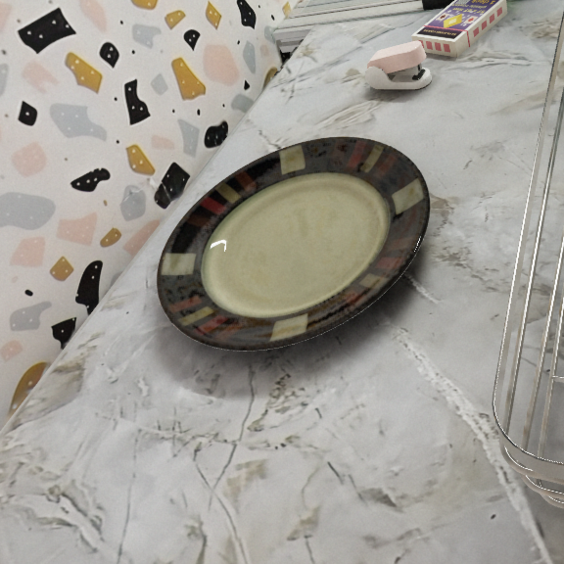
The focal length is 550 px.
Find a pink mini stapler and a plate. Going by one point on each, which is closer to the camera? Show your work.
Pink mini stapler: pixel (408, 57), depth ~ 53.3 cm
Plate: pixel (284, 226), depth ~ 46.7 cm
Compare the depths: 46.7 < 53.3
Closer: plate
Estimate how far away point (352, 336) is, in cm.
37.6
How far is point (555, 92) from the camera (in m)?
0.486
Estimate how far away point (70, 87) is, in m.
0.526
